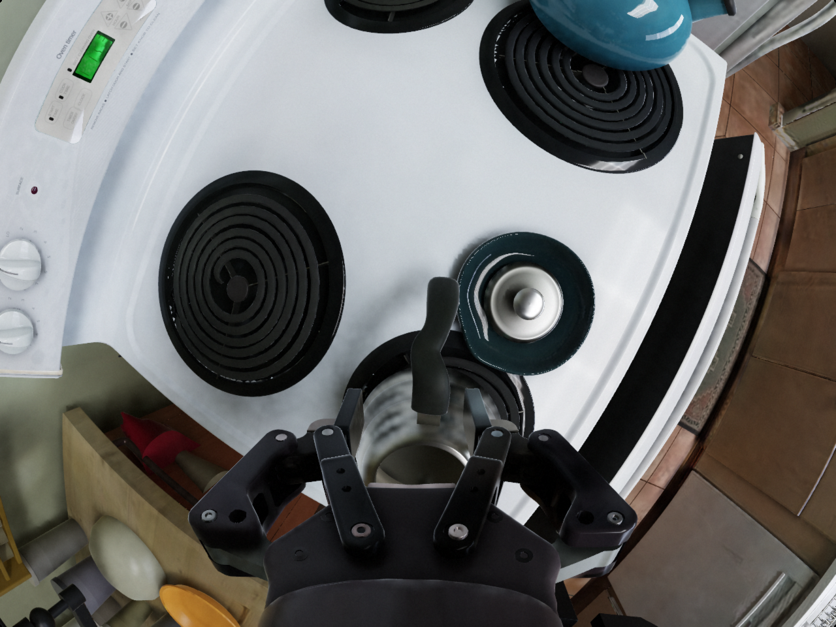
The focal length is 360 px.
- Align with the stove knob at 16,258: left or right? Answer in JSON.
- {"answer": "left"}
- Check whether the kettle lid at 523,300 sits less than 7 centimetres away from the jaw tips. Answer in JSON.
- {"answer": false}
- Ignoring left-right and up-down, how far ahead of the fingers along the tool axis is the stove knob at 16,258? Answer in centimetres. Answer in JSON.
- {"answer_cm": 1.5}
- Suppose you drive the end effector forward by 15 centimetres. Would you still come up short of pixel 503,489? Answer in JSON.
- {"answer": false}
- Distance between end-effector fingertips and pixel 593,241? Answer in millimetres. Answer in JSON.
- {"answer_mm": 248}
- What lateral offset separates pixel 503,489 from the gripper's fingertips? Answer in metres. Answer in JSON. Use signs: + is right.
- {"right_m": 0.093}
